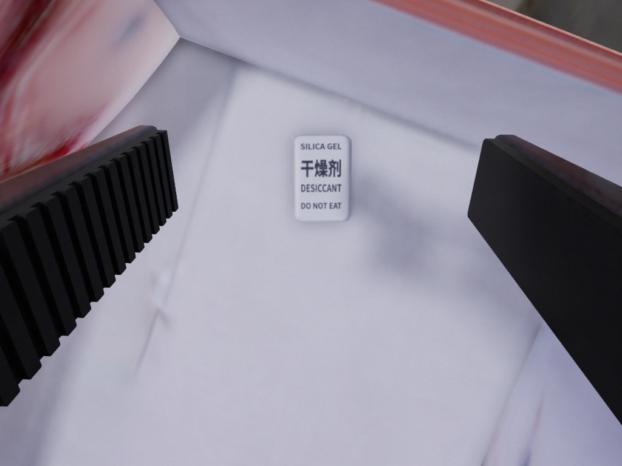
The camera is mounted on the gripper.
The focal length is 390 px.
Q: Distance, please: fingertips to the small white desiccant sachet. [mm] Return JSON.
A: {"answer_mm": 93}
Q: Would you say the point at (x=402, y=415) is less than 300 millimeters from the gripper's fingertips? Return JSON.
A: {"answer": true}
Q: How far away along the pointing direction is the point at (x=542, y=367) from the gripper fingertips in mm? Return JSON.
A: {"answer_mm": 46}
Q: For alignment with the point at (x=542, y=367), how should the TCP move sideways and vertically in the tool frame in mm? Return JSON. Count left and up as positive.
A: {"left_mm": -112, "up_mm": -121}
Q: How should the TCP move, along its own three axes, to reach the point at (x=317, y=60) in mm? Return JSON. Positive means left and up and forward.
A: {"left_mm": 4, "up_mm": 21, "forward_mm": 71}
